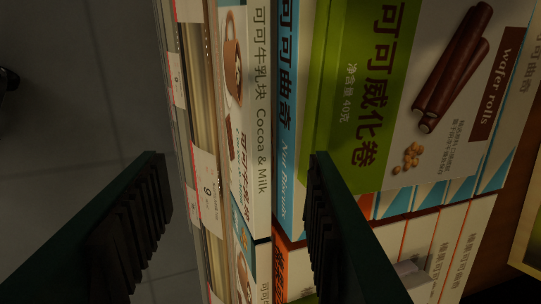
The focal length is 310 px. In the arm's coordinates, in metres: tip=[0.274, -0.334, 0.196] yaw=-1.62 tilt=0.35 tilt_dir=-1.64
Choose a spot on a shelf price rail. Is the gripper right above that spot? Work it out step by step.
Shelf price rail: at (198, 120)
Where the gripper would land: (188, 89)
Gap right in the image ≈ 0.004 m
Gap up in the image ≈ -0.023 m
Image right, in the arm's axes = (cos(yaw), sin(yaw)) = (cos(-1.62), sin(-1.62)) = (-0.049, -0.999)
Image up, in the arm's axes = (-sin(yaw), cos(yaw)) = (0.999, -0.049)
Move = gap right × image right + gap up × image up = 0.004 × (-0.049, -0.999) + (-0.023) × (0.999, -0.049) = (-0.023, -0.003) m
Goal = tip + move = (0.274, -0.334) + (-0.023, -0.003) = (0.251, -0.337) m
Length of the move = √((-0.023)² + (-0.003)²) = 0.023 m
Lined up (within 0.02 m)? 0.023 ≥ 0.02, so no
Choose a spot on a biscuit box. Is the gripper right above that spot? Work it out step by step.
Biscuit box: at (468, 248)
Where the gripper would land: (188, 89)
Gap right in the image ≈ 0.191 m
Gap up in the image ≈ -0.116 m
Image right, in the arm's axes = (cos(yaw), sin(yaw)) = (cos(-1.62), sin(-1.62)) = (-0.049, -0.999)
Image up, in the arm's axes = (-sin(yaw), cos(yaw)) = (0.999, -0.049)
Move = gap right × image right + gap up × image up = 0.191 × (-0.049, -0.999) + (-0.116) × (0.999, -0.049) = (-0.125, -0.185) m
Goal = tip + move = (0.274, -0.334) + (-0.125, -0.185) = (0.149, -0.519) m
Length of the move = √((-0.125)² + (-0.185)²) = 0.223 m
Lined up (within 0.02 m)? 0.223 ≥ 0.02, so no
